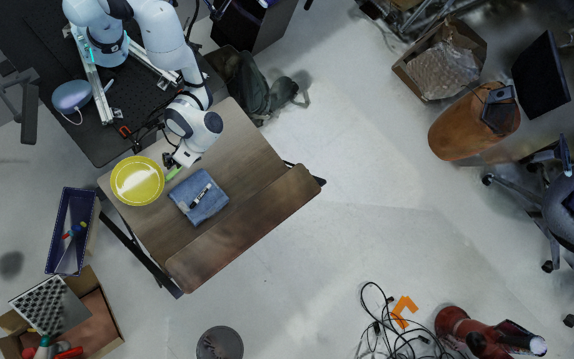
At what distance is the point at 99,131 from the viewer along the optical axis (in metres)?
1.884

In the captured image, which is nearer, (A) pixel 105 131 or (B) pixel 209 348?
(A) pixel 105 131

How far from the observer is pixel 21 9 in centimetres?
194.3

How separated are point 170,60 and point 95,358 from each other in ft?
4.683

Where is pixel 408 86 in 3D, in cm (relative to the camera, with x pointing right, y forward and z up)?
(75.8, 319.9, 57.9)

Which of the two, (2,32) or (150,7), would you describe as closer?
(150,7)

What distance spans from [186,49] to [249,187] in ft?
2.353

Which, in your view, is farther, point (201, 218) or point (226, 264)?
point (201, 218)

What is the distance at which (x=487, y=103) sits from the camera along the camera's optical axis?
2.715 m

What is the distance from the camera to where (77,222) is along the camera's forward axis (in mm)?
2255

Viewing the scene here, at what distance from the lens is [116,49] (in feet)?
5.959

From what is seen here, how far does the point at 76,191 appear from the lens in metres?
2.218

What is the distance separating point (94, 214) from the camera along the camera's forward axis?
7.505 ft

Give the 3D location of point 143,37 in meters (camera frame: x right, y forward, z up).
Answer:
(-0.378, 1.350, 0.373)

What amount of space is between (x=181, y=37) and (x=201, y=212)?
738 millimetres

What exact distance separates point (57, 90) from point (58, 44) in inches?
9.75

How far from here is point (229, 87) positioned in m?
2.569
